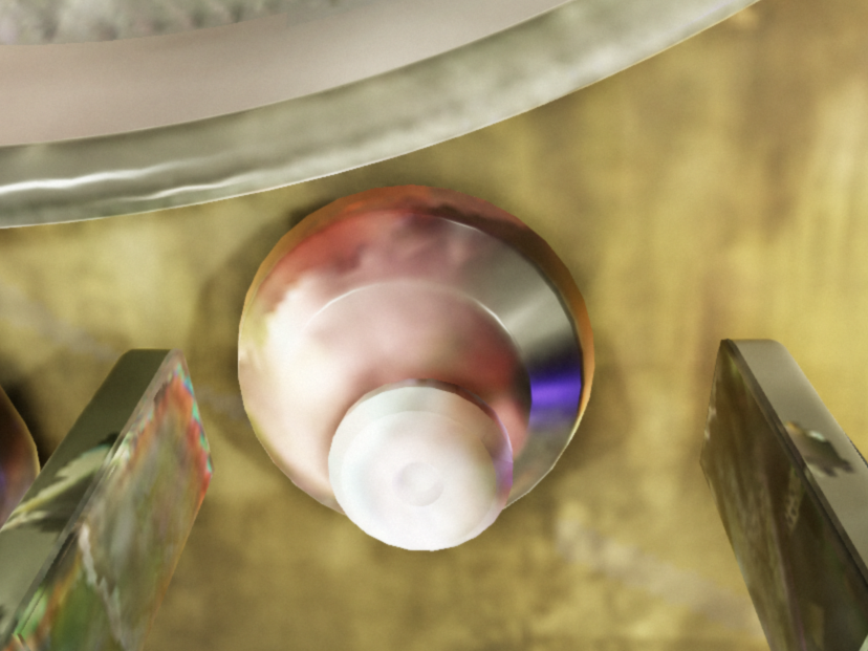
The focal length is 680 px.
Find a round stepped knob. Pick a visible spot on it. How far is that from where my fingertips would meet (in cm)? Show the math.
Where the fingertips would meet: pixel (461, 369), depth ≈ 9.1 cm
Round stepped knob: pixel (413, 354), depth ≈ 7.9 cm
Ahead = object depth - fingertip depth = 7.9 - 9.1 = -1.2 cm
Right of the fingertips ≈ -0.5 cm
Down from the fingertips ≈ -0.3 cm
Total distance = √(ahead² + right² + down²) = √((-1.2)² + (-0.5)² + (-0.3)²) = 1.3 cm
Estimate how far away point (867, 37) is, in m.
0.090
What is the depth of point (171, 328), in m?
0.105
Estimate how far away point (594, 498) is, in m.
0.110
